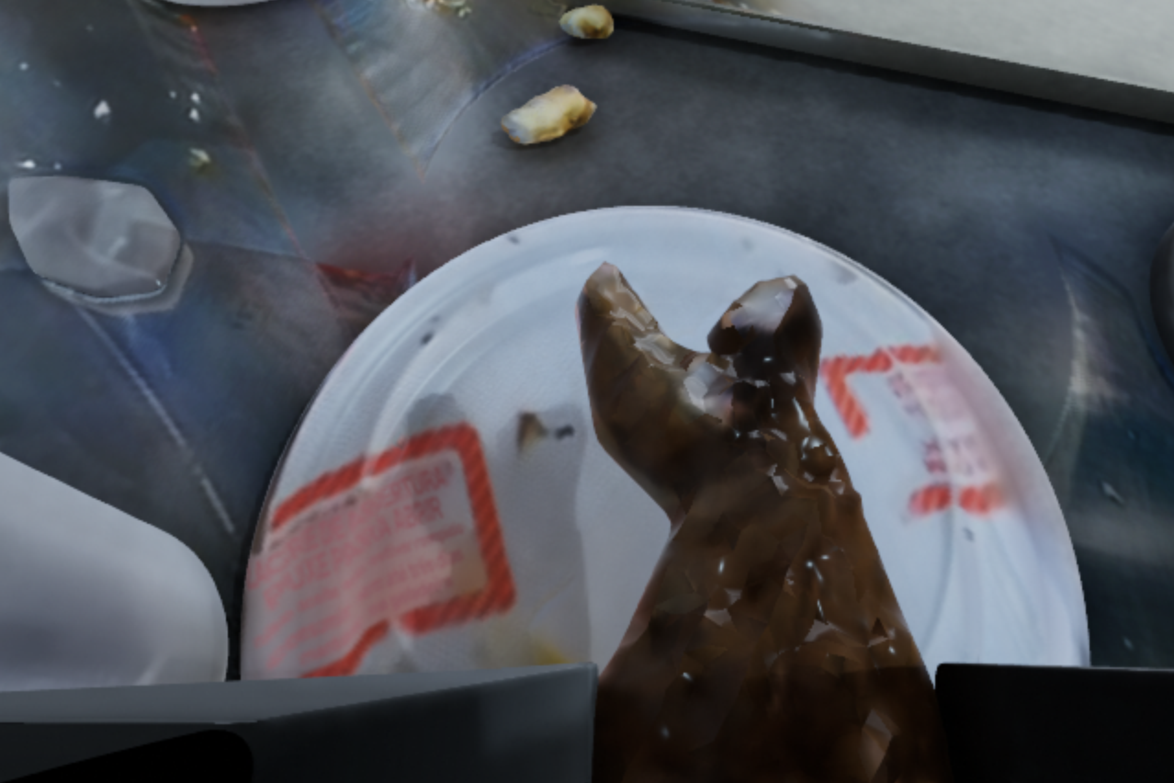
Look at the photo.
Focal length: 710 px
[INFO] gripper opening for the translucent plastic scrap at (78, 215): 4.3 centimeters
[INFO] the translucent plastic scrap at (78, 215) depth (from camera): 19.1 centimeters
